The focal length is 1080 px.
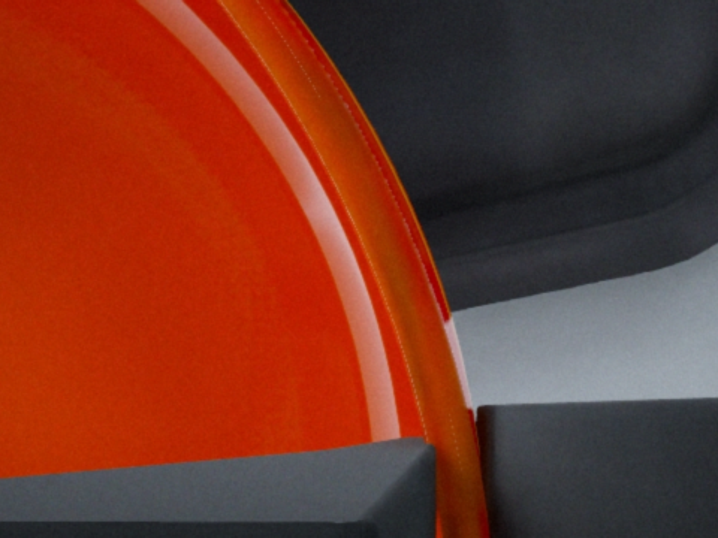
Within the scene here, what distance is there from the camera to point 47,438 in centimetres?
15.3

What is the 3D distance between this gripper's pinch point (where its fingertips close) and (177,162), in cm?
5.7

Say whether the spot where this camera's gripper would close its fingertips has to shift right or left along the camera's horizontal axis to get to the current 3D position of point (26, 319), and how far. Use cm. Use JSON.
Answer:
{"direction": "left", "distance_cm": 5.4}

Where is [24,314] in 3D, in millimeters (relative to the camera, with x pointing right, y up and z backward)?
(-46, -6, -149)

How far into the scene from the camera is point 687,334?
8.78 inches

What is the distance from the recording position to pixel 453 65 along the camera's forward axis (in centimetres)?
22.3

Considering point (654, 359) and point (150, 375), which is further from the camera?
point (654, 359)

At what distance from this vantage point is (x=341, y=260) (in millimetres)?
118

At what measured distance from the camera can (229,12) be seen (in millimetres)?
75

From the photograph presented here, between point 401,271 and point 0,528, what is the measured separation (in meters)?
0.052

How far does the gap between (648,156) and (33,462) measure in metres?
0.129

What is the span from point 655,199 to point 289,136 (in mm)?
103

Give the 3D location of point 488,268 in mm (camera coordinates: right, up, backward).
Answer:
(25, 0, -208)

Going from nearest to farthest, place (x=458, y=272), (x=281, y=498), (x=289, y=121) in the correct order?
(x=281, y=498) < (x=289, y=121) < (x=458, y=272)

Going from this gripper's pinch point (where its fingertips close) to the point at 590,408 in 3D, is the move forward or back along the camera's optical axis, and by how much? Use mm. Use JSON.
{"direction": "back", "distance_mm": 51}

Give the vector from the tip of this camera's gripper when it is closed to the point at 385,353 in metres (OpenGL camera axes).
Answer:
(-0.006, 0.011, -0.018)

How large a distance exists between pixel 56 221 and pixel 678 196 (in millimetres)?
110

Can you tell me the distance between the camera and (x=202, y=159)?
13.0cm

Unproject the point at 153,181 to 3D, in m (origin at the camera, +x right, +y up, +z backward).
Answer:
(-0.026, 0.011, -0.136)

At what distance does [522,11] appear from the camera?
216 millimetres

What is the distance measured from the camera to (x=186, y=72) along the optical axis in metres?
0.123

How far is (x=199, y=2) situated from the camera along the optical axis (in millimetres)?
110

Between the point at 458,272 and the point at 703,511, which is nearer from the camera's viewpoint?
the point at 703,511

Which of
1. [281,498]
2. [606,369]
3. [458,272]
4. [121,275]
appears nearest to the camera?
[281,498]

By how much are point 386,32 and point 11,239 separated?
0.349 feet

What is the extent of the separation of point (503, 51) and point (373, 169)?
0.153m
